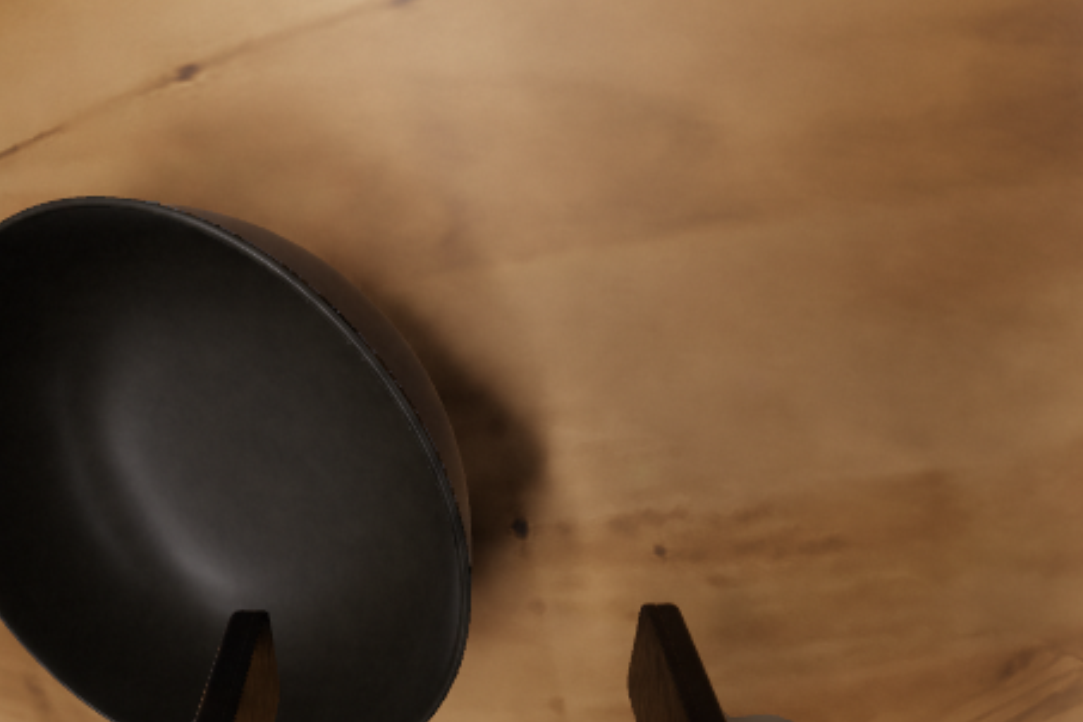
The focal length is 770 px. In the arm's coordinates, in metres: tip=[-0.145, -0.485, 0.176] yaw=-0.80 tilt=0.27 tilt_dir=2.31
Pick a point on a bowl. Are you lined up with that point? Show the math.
Bowl: at (154, 443)
Going straight down, the gripper lands at: (530, 432)
Offset right in the picture: about -0.125 m
Offset up in the picture: about -0.018 m
Picture right, in the arm's axes = (cos(yaw), sin(yaw)) = (cos(-0.80), sin(-0.80)) = (0.697, -0.717)
Picture up, in the arm's axes = (-sin(yaw), cos(yaw)) = (0.717, 0.697)
Move = offset right * picture right + offset up * picture up = -0.125 * (0.697, -0.717) + (-0.018) * (0.717, 0.697) = (-0.100, 0.077) m
Goal = tip + move = (-0.145, -0.485) + (-0.100, 0.077) = (-0.245, -0.408) m
Distance to move = sqrt((-0.100)^2 + 0.077^2) = 0.126 m
Lined up (within 0.02 m)? 0.126 >= 0.02, so no
